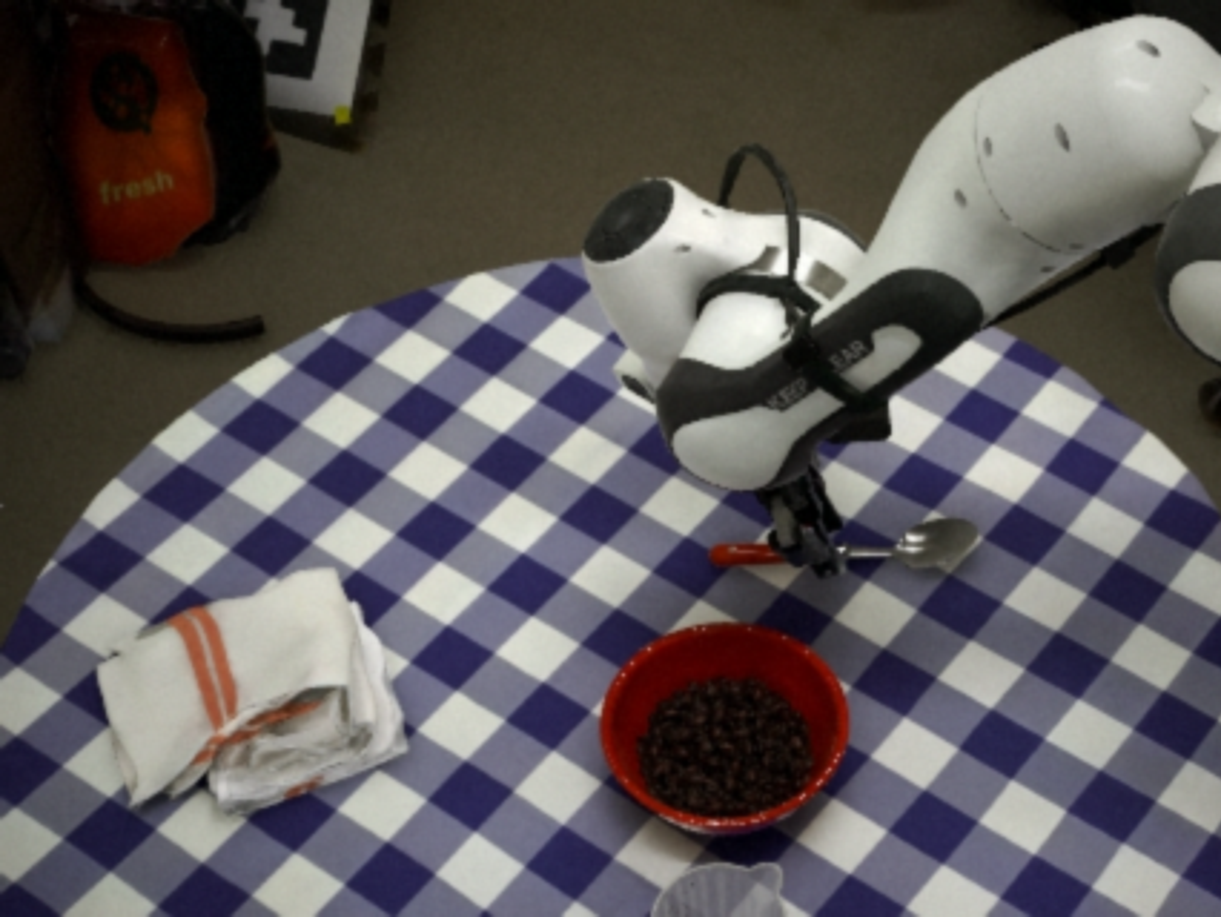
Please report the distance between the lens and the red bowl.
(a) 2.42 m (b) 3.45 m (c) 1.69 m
c
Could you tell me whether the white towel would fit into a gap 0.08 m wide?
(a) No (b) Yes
a
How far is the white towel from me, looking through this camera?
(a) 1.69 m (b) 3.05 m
a
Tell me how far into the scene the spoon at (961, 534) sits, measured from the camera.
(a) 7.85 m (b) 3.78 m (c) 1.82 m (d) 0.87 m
c
